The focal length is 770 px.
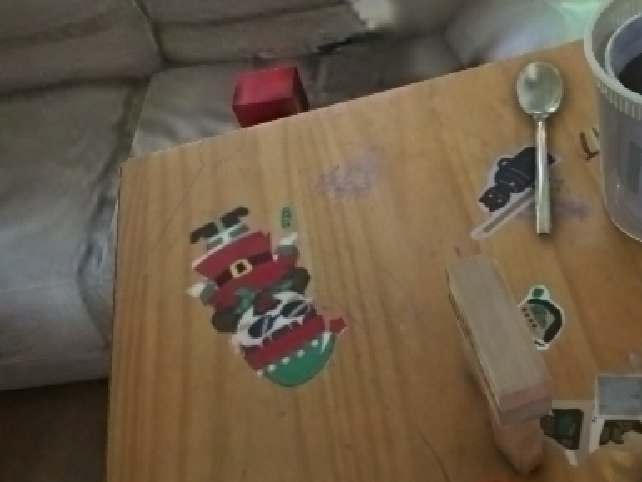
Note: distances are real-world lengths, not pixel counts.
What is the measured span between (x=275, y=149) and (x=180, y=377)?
206 millimetres

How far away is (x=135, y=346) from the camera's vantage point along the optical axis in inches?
21.33

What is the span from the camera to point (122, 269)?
1.933 ft

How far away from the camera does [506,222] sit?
0.525 m

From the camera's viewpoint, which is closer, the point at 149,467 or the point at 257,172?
the point at 149,467

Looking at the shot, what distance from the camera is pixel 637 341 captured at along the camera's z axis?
1.462 ft

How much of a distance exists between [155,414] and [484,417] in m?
0.210

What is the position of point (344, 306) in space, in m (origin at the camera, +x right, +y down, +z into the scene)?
(0.016, 0.044, 0.517)

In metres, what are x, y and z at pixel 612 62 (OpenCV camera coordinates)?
(0.171, -0.105, 0.434)

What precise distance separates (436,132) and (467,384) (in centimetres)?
22.0

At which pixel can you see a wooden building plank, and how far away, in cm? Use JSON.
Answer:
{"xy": [496, 336], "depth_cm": 33.8}

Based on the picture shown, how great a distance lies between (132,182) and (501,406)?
411 mm

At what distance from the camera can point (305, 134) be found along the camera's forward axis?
24.82 inches

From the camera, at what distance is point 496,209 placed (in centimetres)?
53.4

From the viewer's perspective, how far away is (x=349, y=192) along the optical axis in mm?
579

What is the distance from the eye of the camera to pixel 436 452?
438 millimetres

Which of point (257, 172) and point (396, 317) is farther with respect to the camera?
point (257, 172)
